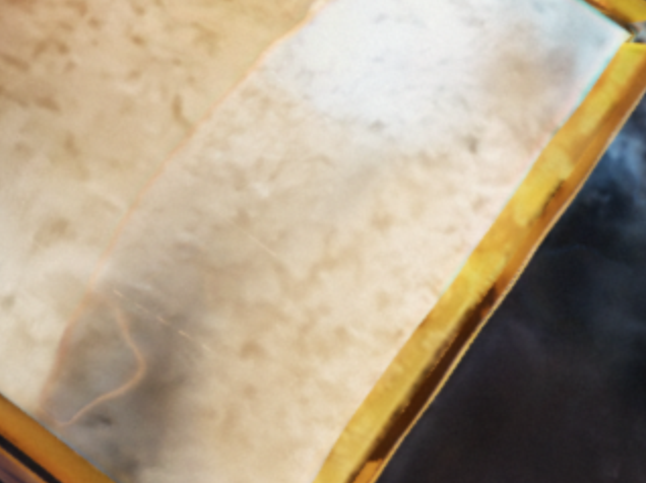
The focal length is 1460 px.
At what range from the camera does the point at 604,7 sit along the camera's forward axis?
44.95 inches

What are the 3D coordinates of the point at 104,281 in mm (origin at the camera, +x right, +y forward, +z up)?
(-159, 1061, -29)

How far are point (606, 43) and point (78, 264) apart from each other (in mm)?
443

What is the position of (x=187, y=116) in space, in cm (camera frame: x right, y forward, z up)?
(-10.2, 109.1, 9.4)

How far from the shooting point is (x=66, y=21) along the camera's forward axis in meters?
1.09

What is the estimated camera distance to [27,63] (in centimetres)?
108.4

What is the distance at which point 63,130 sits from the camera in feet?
3.54

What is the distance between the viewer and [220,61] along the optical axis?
1102 millimetres

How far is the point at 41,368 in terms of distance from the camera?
104.4cm

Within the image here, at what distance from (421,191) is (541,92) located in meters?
0.12

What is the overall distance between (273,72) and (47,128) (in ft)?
0.58

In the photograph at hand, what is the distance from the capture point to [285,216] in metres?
1.08

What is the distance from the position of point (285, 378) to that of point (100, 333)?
0.452ft

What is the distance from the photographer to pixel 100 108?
1085 mm

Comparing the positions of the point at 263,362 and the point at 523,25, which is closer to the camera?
the point at 263,362

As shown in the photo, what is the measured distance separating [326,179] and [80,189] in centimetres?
18.3

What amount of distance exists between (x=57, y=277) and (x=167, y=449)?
0.485 ft

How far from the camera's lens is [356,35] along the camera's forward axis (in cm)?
111.7

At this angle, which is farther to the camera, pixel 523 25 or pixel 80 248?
pixel 523 25

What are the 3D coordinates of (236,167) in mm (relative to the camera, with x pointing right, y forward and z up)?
(-65, 1088, 55)
